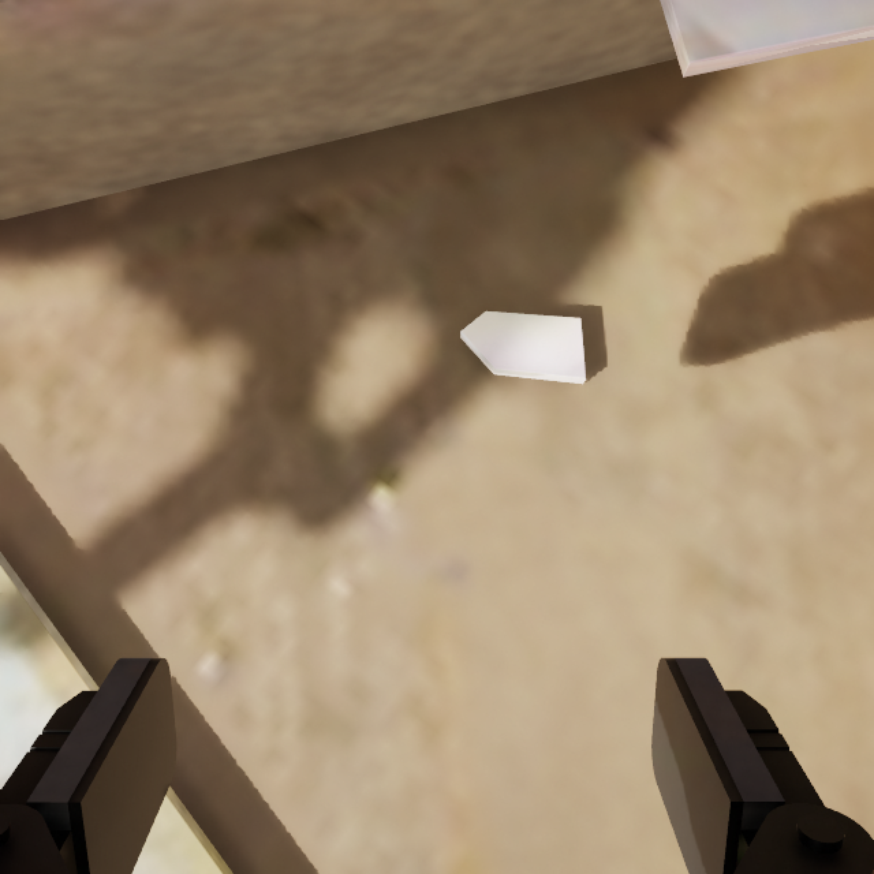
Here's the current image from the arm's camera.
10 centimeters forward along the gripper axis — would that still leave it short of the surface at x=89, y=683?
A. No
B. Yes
A. No

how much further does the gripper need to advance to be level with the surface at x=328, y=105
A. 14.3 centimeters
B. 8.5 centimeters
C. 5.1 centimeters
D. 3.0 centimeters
A. 14.3 centimeters

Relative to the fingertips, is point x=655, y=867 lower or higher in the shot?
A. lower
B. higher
A. lower

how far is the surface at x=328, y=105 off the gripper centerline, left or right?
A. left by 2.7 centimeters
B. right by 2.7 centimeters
A. left by 2.7 centimeters

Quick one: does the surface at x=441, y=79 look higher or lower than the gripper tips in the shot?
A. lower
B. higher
B. higher

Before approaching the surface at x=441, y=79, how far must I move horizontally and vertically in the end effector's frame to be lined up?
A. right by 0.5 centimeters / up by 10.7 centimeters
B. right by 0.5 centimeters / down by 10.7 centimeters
A. right by 0.5 centimeters / up by 10.7 centimeters

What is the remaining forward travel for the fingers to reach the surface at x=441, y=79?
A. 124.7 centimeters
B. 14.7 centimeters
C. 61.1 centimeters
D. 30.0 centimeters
B. 14.7 centimeters

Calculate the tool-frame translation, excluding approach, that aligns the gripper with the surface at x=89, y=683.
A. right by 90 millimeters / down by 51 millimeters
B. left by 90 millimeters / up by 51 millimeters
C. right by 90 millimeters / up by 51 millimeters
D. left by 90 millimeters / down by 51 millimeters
D. left by 90 millimeters / down by 51 millimeters

